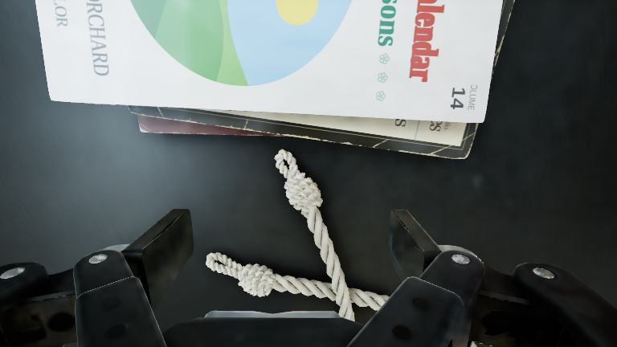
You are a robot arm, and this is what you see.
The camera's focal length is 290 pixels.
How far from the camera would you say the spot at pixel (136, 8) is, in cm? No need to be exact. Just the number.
12
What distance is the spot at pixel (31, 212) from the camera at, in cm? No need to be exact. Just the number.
19
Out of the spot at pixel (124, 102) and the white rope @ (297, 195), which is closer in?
spot at pixel (124, 102)
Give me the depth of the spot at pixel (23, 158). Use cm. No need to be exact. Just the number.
18
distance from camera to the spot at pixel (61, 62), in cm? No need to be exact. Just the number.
12
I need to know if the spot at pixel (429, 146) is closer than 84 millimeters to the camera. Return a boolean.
false
